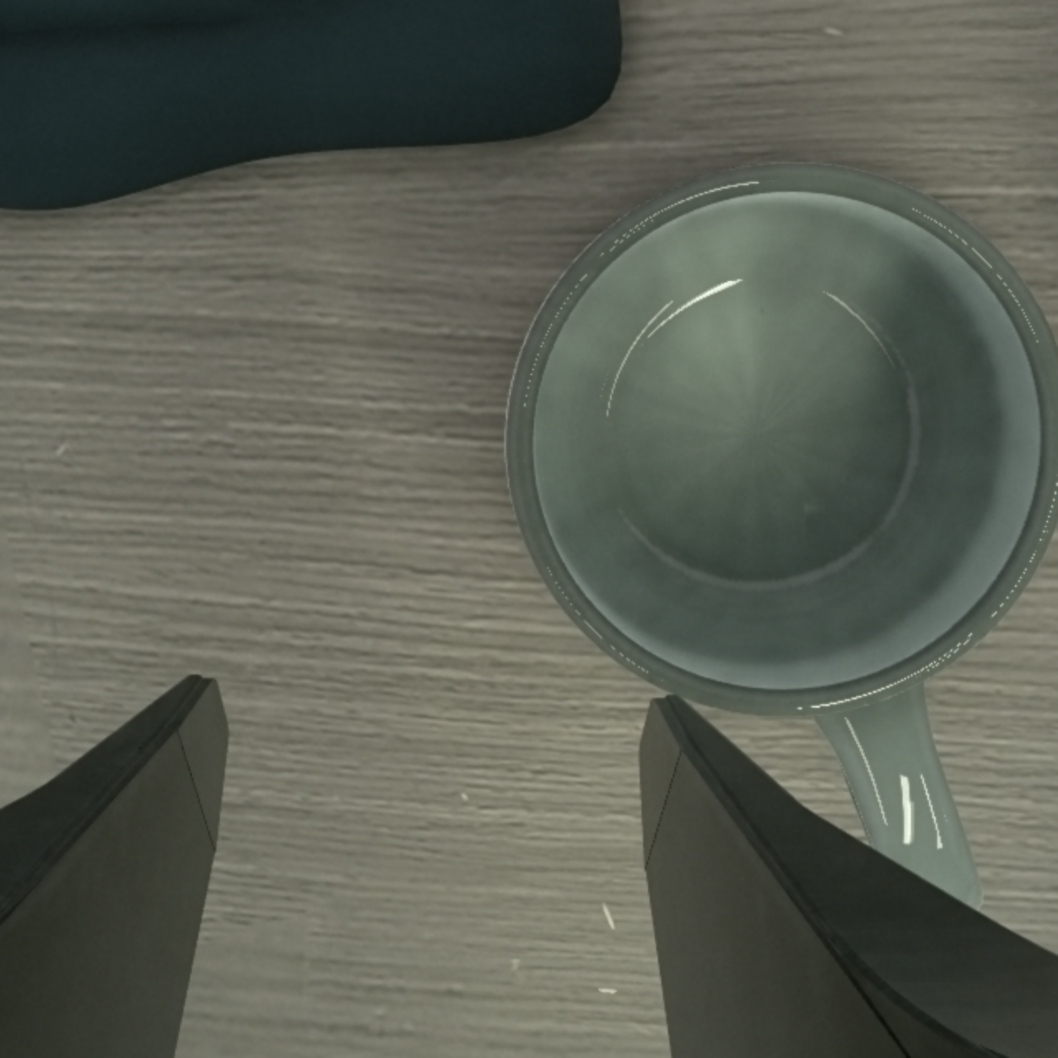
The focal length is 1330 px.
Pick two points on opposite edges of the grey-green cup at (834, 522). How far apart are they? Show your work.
Real size ≈ 7.8 cm
Endpoints: (506, 455), (1039, 564)
Size in pixels = √((1039 - 506)² + (564 - 455)²) = 544 px
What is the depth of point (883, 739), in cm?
20.3
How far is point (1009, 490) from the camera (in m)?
0.224
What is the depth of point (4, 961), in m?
0.082
